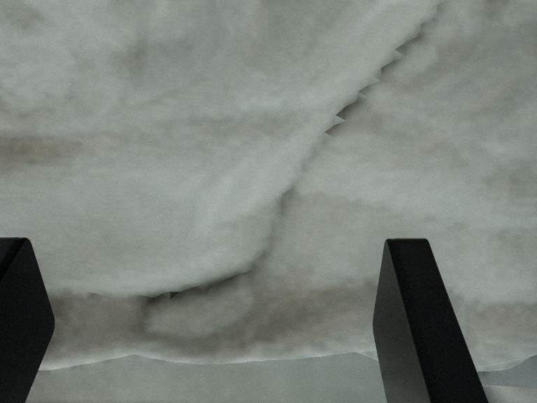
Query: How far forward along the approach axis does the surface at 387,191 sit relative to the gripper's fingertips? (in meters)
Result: Around 0.030 meters
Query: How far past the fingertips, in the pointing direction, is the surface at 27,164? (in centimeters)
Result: Around 3.6 centimeters
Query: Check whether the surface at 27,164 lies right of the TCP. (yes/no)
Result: No
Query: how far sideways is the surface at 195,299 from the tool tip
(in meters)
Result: Left 0.011 meters
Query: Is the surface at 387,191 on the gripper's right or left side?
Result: Right
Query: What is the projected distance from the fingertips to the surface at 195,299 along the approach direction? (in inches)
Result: Around 1.4 inches
